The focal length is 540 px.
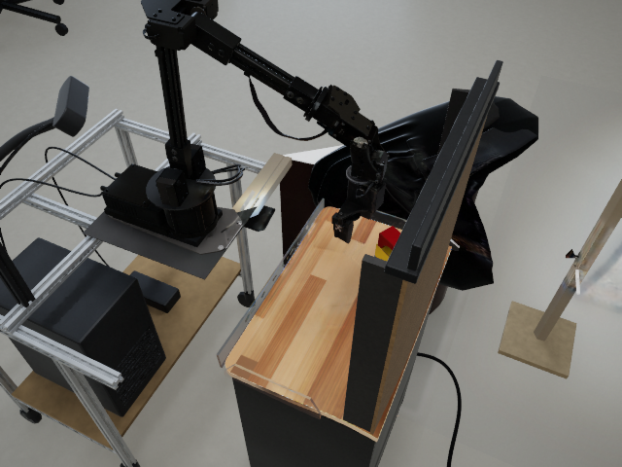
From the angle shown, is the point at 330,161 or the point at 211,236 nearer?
the point at 211,236

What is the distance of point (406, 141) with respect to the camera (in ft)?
3.941

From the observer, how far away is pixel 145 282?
1.343 m

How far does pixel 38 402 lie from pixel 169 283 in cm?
39.6

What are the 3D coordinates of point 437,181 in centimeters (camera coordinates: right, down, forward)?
(13.4, -5.5, 56.5)

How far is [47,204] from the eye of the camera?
103.6 centimetres

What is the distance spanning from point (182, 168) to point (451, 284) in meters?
0.764

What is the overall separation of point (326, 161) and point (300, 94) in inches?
19.43

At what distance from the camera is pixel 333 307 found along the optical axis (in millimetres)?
896

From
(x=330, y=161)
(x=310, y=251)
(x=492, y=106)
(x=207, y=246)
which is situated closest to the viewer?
(x=207, y=246)

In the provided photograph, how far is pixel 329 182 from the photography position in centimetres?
118.4

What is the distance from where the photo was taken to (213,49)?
66.3cm

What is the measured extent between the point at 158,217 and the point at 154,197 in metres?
0.049

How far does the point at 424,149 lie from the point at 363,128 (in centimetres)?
54.5

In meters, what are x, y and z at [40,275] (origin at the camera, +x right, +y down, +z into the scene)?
(-0.515, 0.080, 1.020)

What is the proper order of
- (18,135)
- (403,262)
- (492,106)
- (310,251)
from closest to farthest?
(403,262)
(18,135)
(310,251)
(492,106)

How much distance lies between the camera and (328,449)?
856 millimetres

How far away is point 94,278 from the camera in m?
1.017

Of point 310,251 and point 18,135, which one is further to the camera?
point 310,251

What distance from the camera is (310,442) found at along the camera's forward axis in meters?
0.869

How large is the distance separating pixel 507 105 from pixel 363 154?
80.3cm

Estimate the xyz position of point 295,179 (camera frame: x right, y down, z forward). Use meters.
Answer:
(-0.035, -0.127, 1.259)
